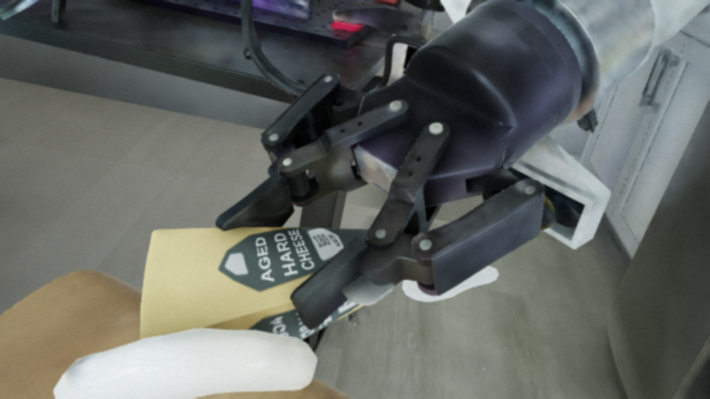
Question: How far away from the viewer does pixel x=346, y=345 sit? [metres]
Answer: 1.268 m.

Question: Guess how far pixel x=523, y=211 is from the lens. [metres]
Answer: 0.223 m.

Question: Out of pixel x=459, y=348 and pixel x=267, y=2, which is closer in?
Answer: Pixel x=267, y=2.

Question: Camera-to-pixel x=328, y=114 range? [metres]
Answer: 0.303 m.

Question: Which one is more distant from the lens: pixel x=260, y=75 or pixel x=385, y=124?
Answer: Pixel x=260, y=75.

